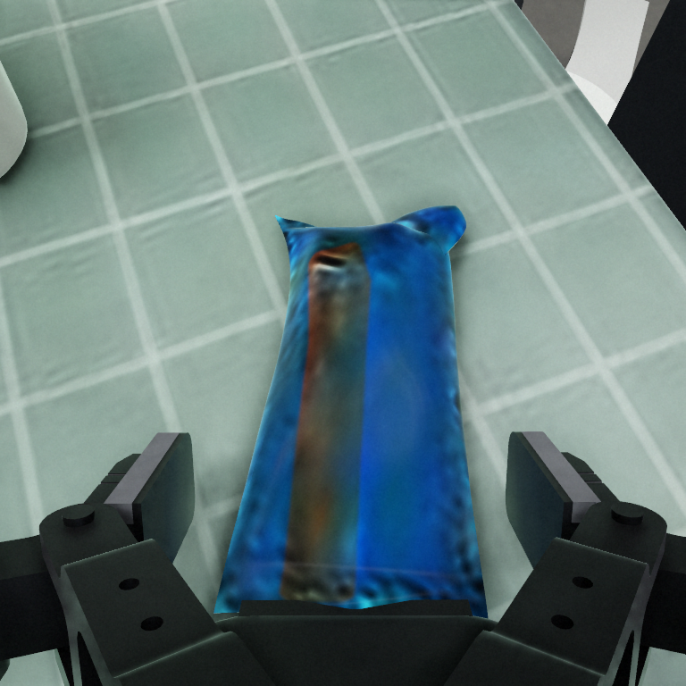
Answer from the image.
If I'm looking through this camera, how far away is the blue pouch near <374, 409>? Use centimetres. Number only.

15.7

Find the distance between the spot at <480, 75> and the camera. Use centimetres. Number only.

23.1

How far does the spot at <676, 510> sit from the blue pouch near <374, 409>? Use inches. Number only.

3.3

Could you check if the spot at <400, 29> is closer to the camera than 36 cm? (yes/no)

yes

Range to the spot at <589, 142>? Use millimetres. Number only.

218

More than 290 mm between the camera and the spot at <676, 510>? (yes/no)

no

